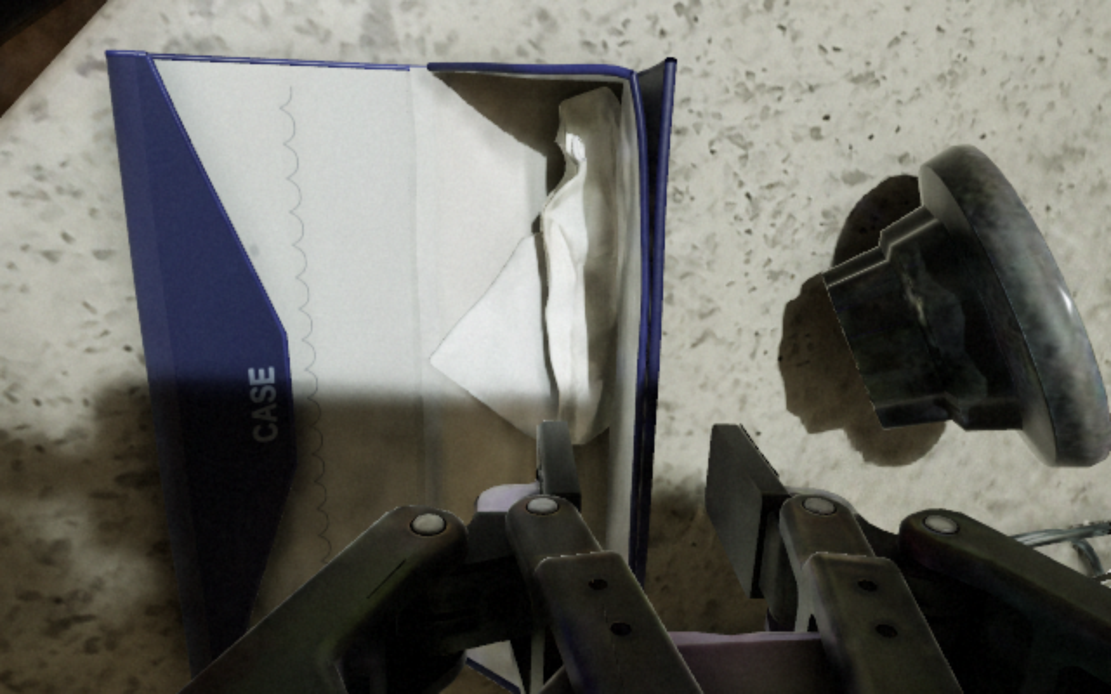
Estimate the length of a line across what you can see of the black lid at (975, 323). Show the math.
Real span: about 5.4 cm
Opposite edges: (859, 370), (1067, 287)
Span in the image = sqrt((1067 - 859)^2 + (370 - 287)^2) = 224 px
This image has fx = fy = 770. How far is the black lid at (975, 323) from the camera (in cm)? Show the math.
Distance = focal length * real span / span in the image = 770 * 5.4 / 224 = 18.6 cm
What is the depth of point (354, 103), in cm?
18.4
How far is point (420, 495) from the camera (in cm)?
21.9
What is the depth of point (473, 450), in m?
0.218
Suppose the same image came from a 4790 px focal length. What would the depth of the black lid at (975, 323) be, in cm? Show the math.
Distance = focal length * real span / span in the image = 4790 * 5.4 / 224 = 115.5 cm
